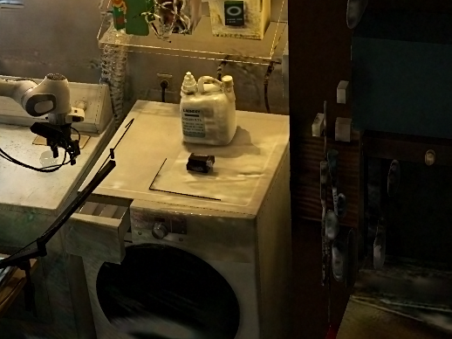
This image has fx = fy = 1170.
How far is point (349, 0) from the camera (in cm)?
338.4
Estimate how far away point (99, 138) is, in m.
4.732
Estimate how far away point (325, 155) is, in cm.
374.3
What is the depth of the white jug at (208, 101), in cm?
454.2
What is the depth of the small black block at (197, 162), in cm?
453.4
